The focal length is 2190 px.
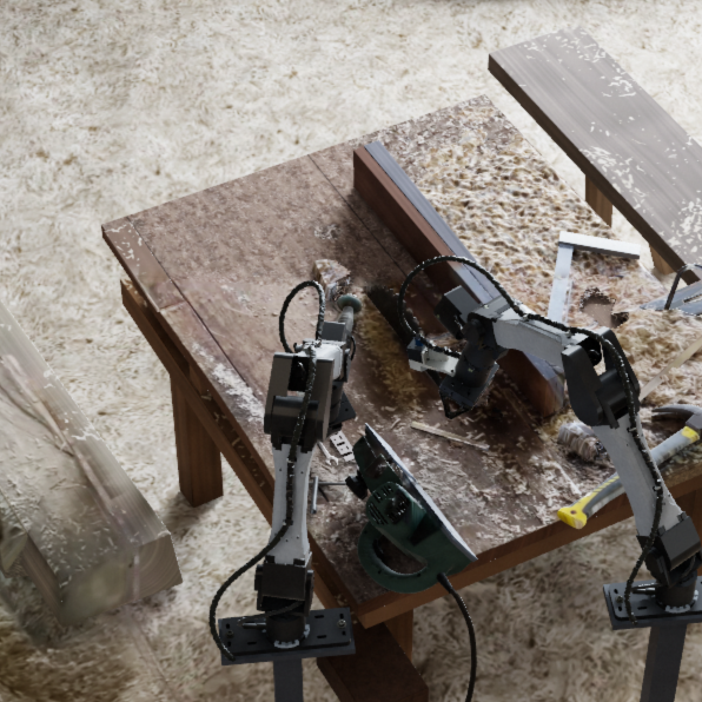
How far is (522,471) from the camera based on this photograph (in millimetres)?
3698

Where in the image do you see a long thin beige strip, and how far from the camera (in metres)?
[644, 388], 3.823 metres

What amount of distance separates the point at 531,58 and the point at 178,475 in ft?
3.827

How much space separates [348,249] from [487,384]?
0.574m

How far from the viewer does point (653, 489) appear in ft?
11.074

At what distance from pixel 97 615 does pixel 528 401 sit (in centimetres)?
108.5

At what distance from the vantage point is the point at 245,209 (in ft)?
13.724

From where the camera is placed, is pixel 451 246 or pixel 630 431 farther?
pixel 451 246

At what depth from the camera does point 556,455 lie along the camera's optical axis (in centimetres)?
372.5

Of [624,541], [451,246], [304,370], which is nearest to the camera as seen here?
[304,370]

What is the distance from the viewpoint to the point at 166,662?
4.265m

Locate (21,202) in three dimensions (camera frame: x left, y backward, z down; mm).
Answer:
(810, -5381, -367)

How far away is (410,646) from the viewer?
3787 millimetres

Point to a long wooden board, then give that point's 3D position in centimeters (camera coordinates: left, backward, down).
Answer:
[377, 191], at (-5.0, -412.4, -30.1)

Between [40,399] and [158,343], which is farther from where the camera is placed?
[40,399]

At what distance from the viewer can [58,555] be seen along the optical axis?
14.045ft

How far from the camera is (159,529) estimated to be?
14.197 feet

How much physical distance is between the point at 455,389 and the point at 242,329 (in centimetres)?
50.9

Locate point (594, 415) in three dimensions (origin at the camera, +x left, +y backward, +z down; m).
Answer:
(-0.370, -3.330, 0.098)
